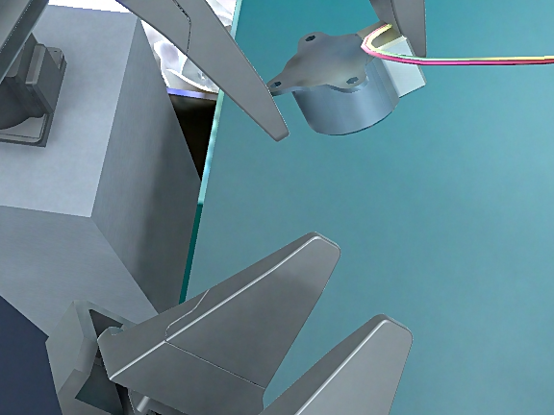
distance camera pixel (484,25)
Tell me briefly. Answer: The scene depth at pixel (484,25) is 65.0 centimetres.
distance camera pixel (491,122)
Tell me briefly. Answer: The scene depth at pixel (491,122) is 62.7 centimetres.
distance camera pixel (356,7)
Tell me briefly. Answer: The scene depth at pixel (356,7) is 66.1 centimetres.
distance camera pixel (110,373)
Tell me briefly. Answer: The scene depth at pixel (110,373) is 30.8 centimetres.
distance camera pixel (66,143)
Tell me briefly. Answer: The scene depth at pixel (66,143) is 64.4 centimetres.
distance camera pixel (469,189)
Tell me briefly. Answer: The scene depth at pixel (469,189) is 61.4 centimetres.
